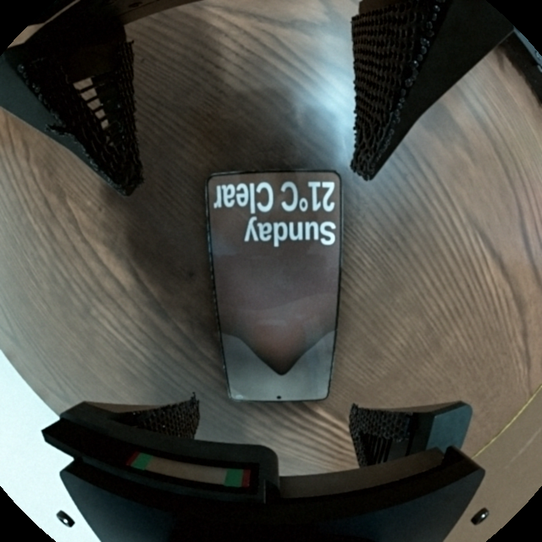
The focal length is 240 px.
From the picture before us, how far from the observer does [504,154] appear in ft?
0.367

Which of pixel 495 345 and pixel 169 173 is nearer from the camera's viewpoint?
pixel 169 173

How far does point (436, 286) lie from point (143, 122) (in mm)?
236

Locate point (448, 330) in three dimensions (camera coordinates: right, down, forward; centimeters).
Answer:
(14.7, 4.9, 15.5)

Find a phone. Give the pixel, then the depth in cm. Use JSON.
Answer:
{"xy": [300, 215], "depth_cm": 12.8}

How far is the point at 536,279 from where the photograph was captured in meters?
0.138

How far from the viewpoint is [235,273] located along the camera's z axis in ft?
0.454

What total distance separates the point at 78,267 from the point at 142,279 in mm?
69

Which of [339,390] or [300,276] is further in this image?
[339,390]

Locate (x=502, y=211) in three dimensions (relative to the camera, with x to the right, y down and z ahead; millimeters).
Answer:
(191, -49, 126)

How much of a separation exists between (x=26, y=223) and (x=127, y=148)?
19.4cm

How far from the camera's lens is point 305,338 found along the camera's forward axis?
5.84 inches

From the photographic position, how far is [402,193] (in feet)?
0.425

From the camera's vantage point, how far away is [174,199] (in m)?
0.136

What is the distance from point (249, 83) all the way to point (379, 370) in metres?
0.225

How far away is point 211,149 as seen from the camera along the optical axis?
127 mm

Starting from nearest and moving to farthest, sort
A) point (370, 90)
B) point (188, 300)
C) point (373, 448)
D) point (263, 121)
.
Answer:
point (370, 90) → point (373, 448) → point (263, 121) → point (188, 300)

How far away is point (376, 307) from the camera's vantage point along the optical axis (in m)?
0.151
